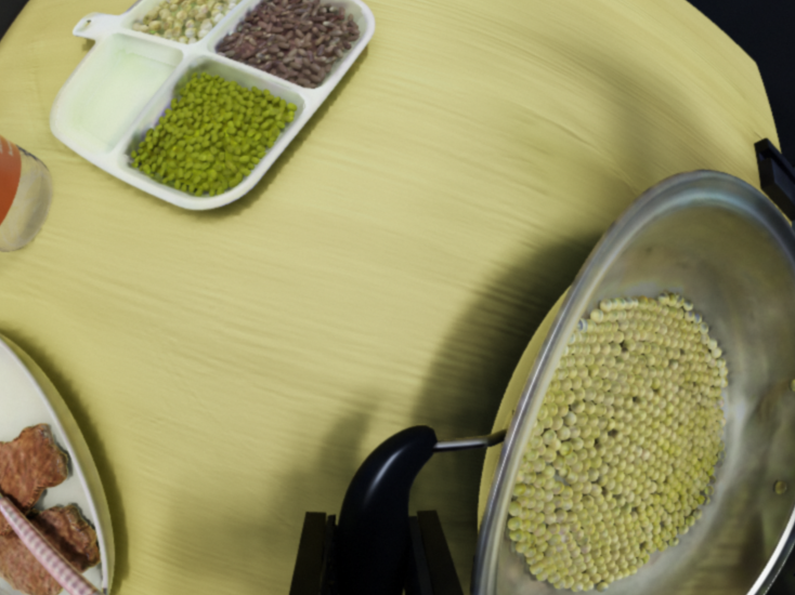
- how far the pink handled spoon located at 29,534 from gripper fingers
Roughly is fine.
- 19 centimeters
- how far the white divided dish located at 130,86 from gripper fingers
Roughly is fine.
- 27 centimeters
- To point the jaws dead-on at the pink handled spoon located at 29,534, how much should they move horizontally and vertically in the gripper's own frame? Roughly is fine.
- left 18 centimeters; down 5 centimeters
